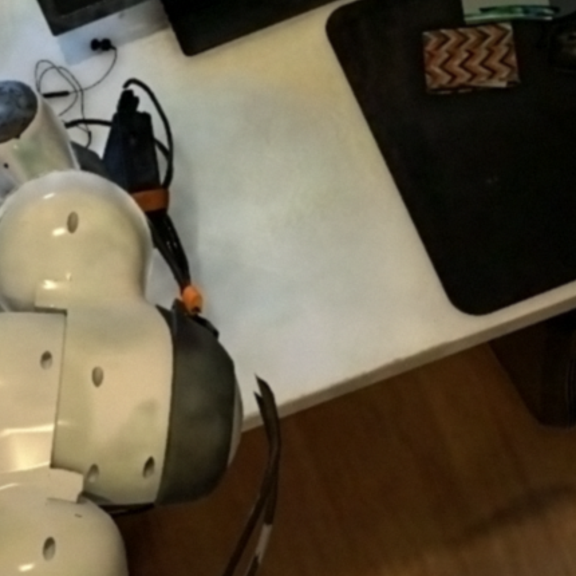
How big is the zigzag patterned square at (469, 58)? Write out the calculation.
Real size ≈ 10.0 cm
Endpoints: (424, 64), (515, 53)
Size in the image = √((515 - 424)² + (64 - 53)²) = 92 px
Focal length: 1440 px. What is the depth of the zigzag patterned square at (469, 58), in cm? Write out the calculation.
Depth = focal length · real size / size in the image = 1440 · 10.0 / 92 = 156.5 cm
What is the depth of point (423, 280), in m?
1.484
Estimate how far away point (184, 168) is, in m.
1.565
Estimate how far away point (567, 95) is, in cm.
156.5
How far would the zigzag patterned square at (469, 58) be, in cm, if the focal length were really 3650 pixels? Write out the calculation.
Depth = focal length · real size / size in the image = 3650 · 10.0 / 92 = 396.7 cm
